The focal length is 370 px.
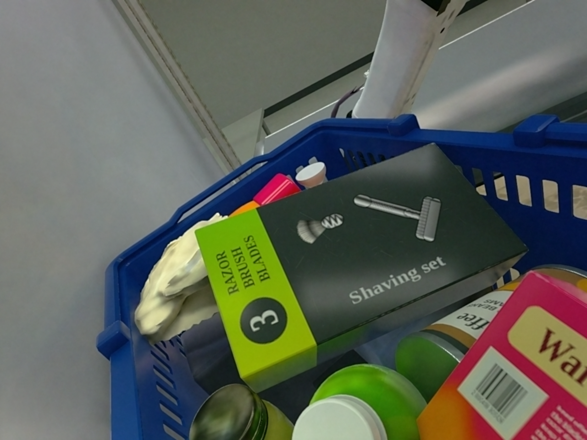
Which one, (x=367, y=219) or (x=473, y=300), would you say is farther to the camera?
(x=473, y=300)

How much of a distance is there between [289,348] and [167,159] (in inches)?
19.55

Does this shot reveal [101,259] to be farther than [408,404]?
Yes

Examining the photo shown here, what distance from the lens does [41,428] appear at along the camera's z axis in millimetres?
258

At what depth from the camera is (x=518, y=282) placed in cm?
20.7

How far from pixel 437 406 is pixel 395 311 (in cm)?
5.4

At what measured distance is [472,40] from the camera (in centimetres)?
103.3

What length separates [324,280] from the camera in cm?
21.3

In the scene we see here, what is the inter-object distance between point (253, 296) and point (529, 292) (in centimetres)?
13.3

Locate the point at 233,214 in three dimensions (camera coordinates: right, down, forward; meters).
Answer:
(-0.062, -0.005, 0.381)

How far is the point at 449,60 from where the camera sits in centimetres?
99.2

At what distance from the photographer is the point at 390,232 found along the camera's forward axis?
0.228 meters

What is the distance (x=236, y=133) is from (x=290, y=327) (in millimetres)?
1445

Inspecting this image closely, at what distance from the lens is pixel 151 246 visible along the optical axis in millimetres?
378

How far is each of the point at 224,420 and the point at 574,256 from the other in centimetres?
22.6

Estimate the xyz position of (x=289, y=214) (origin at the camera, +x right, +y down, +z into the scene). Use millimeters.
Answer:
(-3, -3, 238)

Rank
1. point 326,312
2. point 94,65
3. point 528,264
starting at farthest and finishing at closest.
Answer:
point 94,65 > point 528,264 > point 326,312

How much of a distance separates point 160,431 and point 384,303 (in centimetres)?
13.9

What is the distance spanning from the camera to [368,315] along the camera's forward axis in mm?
200

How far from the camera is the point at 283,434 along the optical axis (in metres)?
0.185

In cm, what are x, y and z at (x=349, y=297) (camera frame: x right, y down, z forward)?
(3.1, 4.3, 20.6)

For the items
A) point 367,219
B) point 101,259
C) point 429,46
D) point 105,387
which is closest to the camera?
point 367,219

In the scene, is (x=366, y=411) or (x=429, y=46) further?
(x=429, y=46)
